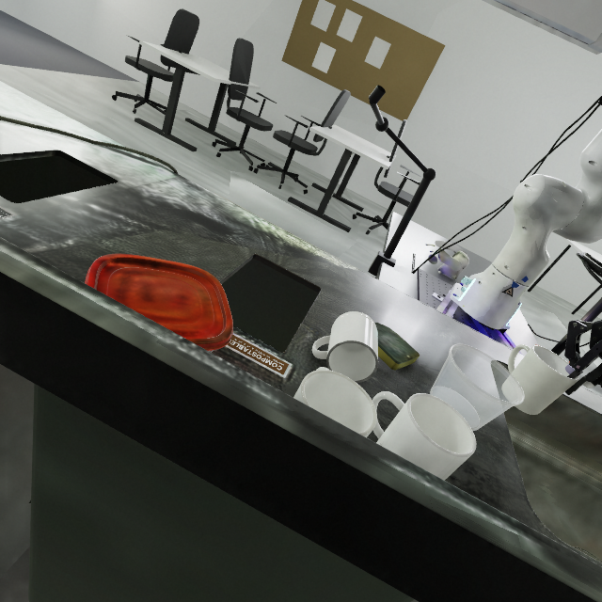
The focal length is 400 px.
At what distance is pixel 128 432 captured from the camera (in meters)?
0.35

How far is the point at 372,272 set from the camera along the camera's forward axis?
1.40m

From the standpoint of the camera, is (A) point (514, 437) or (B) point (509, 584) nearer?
(B) point (509, 584)

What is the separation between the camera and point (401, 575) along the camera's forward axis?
0.33 m

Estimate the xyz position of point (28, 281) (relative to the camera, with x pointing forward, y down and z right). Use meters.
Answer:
(0.317, -0.015, -0.218)

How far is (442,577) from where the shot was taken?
0.32m

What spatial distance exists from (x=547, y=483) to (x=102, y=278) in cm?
88.8

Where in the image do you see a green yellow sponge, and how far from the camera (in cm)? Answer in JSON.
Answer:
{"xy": [388, 342], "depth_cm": 64.5}

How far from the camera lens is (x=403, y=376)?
618mm

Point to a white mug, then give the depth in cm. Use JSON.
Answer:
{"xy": [343, 356], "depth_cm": 58.9}

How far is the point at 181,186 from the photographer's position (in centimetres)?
87.7

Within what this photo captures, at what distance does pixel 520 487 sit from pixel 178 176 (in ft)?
2.89

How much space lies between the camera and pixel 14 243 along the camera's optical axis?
50.4 centimetres

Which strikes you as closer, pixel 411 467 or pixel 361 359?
pixel 411 467

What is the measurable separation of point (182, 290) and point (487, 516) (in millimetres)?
382

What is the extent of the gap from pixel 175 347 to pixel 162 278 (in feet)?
0.60

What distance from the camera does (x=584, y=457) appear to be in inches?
33.25

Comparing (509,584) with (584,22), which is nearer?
(509,584)

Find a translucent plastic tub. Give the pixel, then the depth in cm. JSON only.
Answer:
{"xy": [457, 387], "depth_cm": 54.8}

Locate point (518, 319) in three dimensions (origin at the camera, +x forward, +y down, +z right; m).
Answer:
(1.474, 0.068, 0.812)
